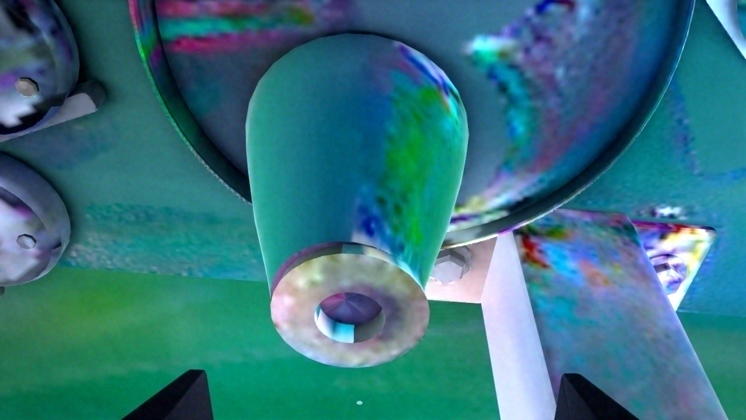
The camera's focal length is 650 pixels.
The spot at pixel (309, 208): still ahead of the fingertips after they advance 2 in in the direction they face? (Y/N)
N
Could you tell me how far to the left or right the spot at pixel (273, 417) is from the fingers?
2.0 in left
How far is the spot at pixel (271, 374) displaced sideways from the gripper fingers?
1.9 in left
By how much, and which way, is the spot at pixel (309, 208) off to the side of the gripper?
0.6 in left
In the eye-in-hand camera, how far vertically is the spot at pixel (273, 417) from the gripper's approach line?
5.4 in down
If the hand keeps moving straight where it points, how far until the fingertips are level with the spot at pixel (271, 374)?
5.0 in
